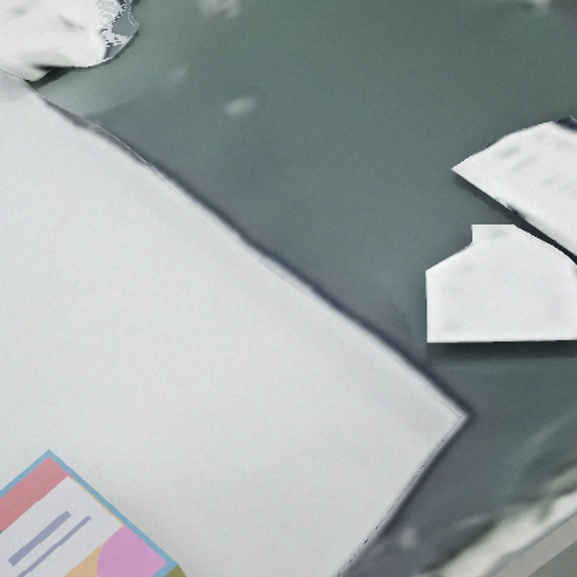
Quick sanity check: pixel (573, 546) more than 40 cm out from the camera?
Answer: Yes
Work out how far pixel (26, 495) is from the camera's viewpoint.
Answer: 25.6 cm
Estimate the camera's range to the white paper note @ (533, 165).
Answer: 34.2 cm
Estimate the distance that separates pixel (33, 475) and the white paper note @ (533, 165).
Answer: 20.1 cm
